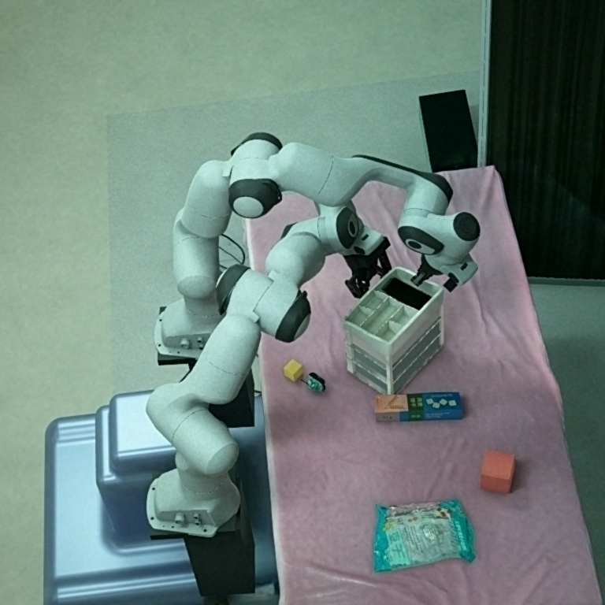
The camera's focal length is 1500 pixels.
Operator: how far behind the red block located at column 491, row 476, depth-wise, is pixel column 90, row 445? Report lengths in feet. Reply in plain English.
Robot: Pixel column 90, row 445 is farther by 2.1 feet.
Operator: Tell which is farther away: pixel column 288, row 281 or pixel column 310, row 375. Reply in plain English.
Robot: It's pixel column 310, row 375.
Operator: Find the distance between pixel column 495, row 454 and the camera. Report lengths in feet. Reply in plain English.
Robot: Close to 11.7 feet.
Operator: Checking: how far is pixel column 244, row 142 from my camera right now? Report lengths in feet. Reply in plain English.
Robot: Maybe 11.2 feet.
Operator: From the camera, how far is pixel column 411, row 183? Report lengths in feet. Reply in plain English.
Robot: I'd estimate 11.3 feet.
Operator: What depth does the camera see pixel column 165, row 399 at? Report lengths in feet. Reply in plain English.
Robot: Around 10.9 feet.
